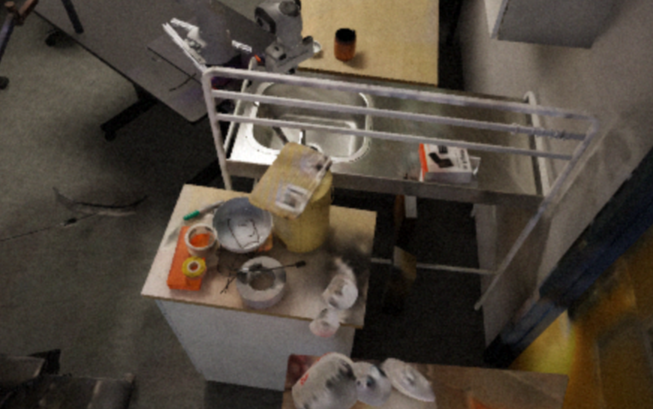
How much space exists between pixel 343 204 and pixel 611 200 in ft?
5.48

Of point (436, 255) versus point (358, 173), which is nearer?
point (358, 173)

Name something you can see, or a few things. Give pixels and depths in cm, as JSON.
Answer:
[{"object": "clear packing tape roll", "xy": [192, 252], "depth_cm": 161.1}, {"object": "white plastic bag", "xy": [316, 396], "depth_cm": 140.7}, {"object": "large yellow canister", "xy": [304, 229], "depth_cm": 156.2}, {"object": "wooden board", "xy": [294, 161], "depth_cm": 150.9}]

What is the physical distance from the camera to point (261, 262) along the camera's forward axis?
157.7 centimetres

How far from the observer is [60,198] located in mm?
2865

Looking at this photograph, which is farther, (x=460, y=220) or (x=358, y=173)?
(x=460, y=220)

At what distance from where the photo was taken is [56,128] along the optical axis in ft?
10.23

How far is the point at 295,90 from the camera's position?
212.6cm

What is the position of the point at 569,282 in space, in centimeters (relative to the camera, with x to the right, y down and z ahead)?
(79.6, 25.5, 167.4)

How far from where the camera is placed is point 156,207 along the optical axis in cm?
284.5

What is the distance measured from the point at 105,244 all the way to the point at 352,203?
1255mm

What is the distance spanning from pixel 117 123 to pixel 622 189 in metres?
2.59

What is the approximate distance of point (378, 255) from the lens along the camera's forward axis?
106.79 inches

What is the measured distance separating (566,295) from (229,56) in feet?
5.25

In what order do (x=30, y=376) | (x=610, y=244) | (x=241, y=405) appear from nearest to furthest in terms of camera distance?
(x=610, y=244)
(x=30, y=376)
(x=241, y=405)

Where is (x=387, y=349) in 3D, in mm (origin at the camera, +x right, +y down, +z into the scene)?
(285, 666, 2454)

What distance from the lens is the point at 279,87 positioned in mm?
2113

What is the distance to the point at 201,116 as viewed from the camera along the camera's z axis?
209.9 cm
